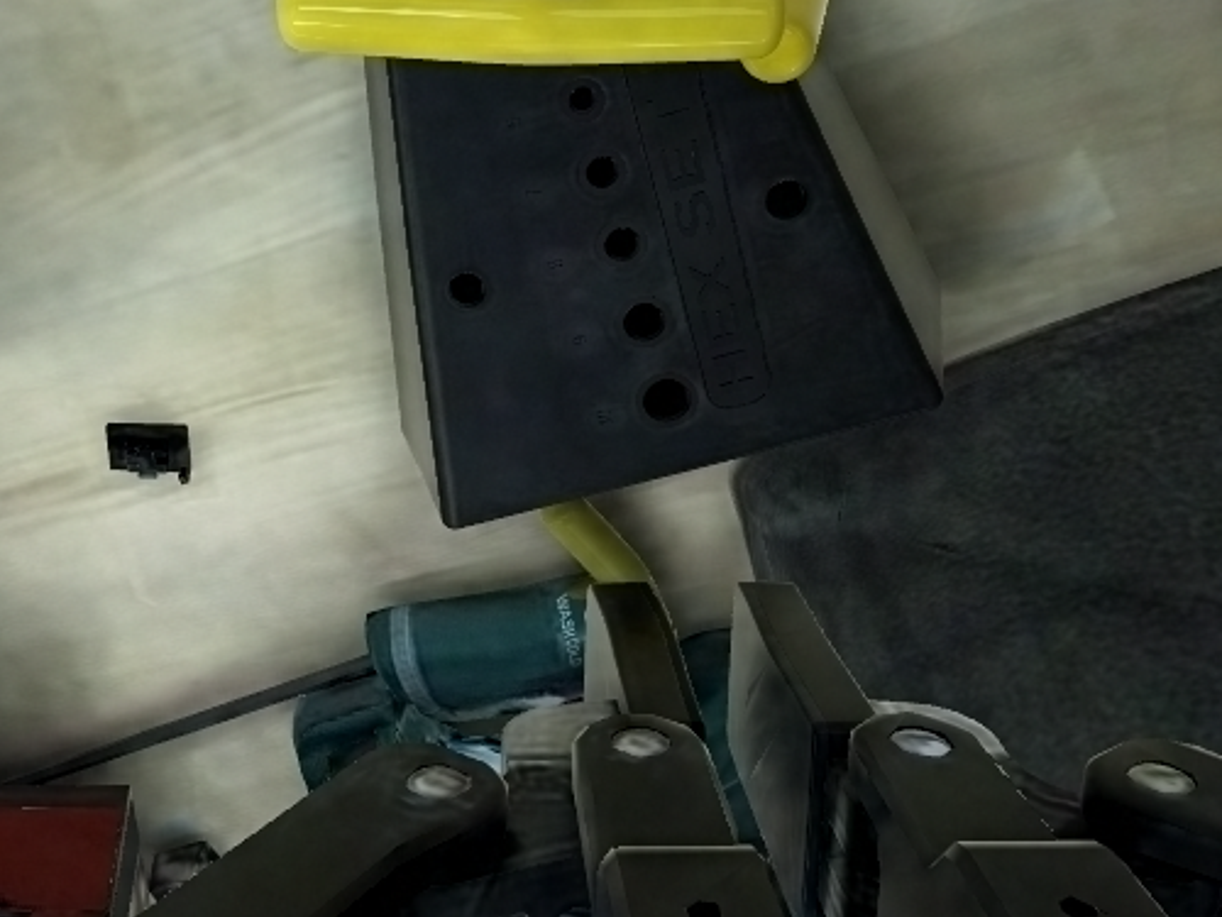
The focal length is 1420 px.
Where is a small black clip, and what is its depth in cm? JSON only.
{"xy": [172, 448], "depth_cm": 41.5}
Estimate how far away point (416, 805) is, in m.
0.115
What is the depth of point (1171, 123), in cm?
36.0
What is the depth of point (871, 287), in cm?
33.8
